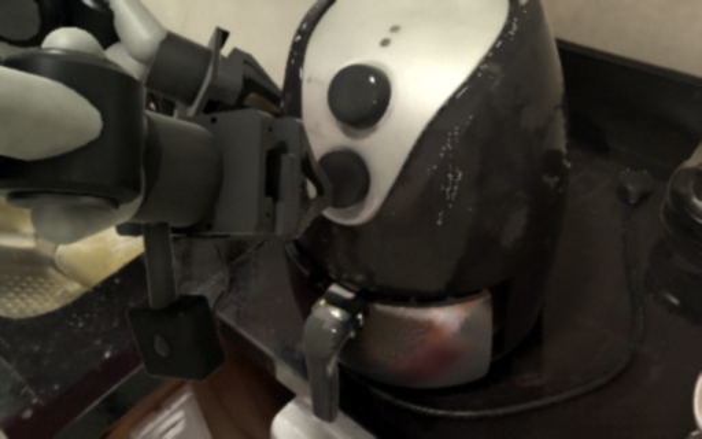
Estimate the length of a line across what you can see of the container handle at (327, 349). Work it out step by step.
Physical size ≈ 11.0 cm
Edge pixels: (312, 404), (344, 289)
Apparent size = √((344 − 312)² + (404 − 289)²) = 119 px
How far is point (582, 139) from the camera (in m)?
0.891
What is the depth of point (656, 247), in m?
0.734
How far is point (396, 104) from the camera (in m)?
0.477
